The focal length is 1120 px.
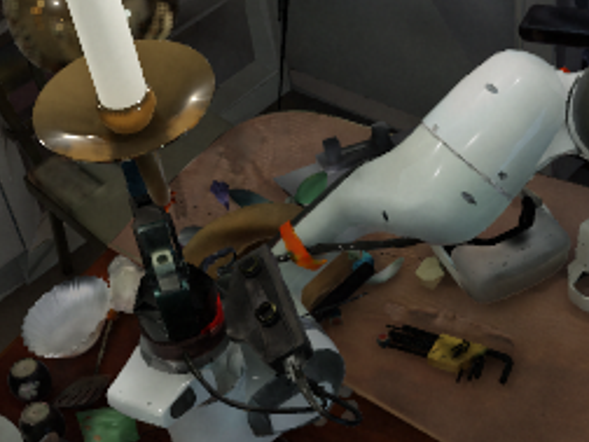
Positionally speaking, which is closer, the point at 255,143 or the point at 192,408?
the point at 192,408

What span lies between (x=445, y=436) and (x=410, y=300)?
0.908 feet

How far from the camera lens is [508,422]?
1559 mm

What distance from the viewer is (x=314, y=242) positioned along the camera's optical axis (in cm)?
109.9

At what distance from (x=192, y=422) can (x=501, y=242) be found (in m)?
0.82

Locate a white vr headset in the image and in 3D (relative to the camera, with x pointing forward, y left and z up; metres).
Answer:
[529,267], at (1.687, -0.353, -0.071)

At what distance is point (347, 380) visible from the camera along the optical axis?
1657 millimetres

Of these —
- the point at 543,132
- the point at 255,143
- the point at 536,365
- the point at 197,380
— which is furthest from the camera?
the point at 255,143

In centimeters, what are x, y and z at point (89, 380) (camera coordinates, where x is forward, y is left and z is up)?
(171.5, 31.8, -24.7)

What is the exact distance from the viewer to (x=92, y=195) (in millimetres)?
2653

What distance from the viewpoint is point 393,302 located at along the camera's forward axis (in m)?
1.77

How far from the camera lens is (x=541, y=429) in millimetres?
1543

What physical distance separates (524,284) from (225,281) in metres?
0.74

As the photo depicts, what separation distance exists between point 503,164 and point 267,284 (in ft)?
0.76

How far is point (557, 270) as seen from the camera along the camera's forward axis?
1753mm

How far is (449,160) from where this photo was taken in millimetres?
988

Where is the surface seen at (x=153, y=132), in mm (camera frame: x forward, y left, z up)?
(506, 64, 40)

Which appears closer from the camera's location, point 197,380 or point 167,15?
point 167,15
